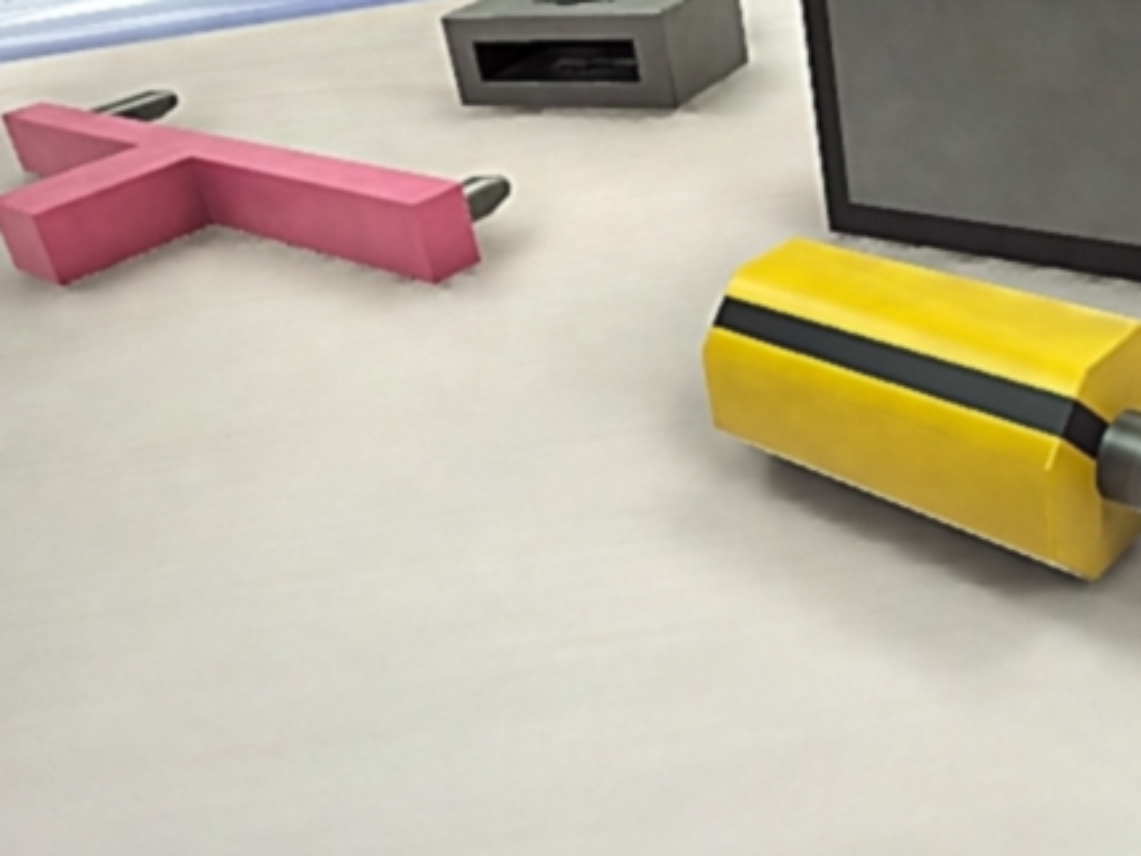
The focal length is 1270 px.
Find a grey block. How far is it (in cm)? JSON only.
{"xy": [661, 19], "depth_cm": 18.5}
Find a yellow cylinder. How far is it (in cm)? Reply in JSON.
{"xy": [944, 384], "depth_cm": 8.1}
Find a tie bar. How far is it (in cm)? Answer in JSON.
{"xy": [136, 210], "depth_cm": 16.4}
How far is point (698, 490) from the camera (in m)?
0.099
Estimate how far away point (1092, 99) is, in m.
0.114
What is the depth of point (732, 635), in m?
0.083
